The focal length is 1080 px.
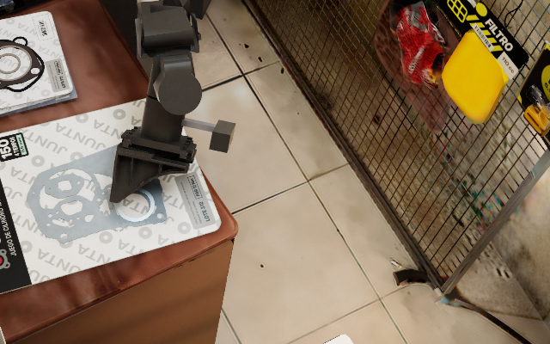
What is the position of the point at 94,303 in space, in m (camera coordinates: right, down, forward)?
(-0.245, 0.178, 1.470)

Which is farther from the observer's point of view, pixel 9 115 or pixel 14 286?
pixel 9 115

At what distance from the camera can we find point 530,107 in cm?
193.9

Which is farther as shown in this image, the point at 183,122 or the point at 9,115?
the point at 9,115

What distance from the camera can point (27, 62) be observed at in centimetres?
163.1

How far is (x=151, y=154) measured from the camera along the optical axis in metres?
1.466

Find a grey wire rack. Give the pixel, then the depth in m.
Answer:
(494, 226), 2.189 m

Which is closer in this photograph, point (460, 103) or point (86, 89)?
point (86, 89)

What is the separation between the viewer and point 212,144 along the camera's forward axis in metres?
1.457

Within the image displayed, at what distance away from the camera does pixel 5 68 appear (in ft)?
5.322

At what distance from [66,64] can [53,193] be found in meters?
0.221

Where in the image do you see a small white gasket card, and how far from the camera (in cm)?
[25,105], 159.6 cm

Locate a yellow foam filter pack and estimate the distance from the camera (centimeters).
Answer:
(475,58), 204.4 centimeters

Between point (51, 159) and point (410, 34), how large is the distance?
888mm

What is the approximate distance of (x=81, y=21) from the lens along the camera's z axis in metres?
1.695

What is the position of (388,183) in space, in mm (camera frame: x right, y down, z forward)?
(262, 27, 2489)

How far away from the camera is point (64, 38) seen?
1.676m

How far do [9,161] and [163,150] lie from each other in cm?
23.7

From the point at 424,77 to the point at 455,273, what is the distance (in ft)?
1.493

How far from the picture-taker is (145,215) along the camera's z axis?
153.8 cm
